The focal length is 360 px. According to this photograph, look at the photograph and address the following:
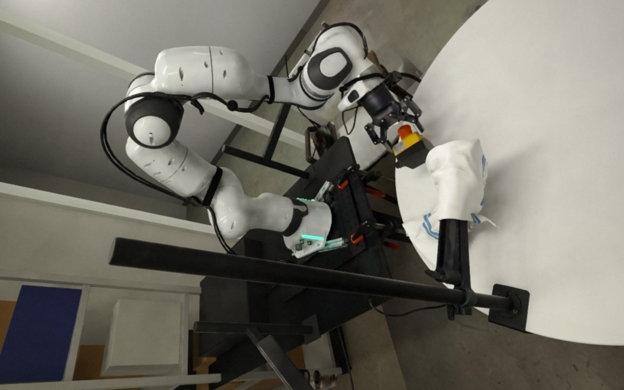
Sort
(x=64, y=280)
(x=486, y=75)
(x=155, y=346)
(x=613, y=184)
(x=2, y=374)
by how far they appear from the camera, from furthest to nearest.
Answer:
(x=155, y=346)
(x=64, y=280)
(x=2, y=374)
(x=486, y=75)
(x=613, y=184)

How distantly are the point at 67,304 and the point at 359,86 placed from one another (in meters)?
1.418

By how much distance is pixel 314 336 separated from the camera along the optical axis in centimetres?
113.1

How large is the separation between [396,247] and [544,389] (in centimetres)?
77.1

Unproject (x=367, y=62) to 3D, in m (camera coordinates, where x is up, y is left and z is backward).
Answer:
(0.320, -0.135, -0.861)

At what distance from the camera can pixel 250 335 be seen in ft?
3.226

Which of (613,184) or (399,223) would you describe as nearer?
(613,184)

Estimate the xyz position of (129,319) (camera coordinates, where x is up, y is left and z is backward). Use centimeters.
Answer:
(-53.5, 78.8, -154.0)

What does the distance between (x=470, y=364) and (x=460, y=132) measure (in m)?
1.051

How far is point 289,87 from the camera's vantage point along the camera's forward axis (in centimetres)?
91.4

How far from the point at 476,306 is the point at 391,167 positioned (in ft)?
4.942

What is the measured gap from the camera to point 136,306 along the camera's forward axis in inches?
62.43

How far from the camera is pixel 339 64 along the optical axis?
82.0cm

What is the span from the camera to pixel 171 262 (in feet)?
1.178

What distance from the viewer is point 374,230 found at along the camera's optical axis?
103.5 cm

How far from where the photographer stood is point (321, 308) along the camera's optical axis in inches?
45.02

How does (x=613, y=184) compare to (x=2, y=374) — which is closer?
(x=613, y=184)

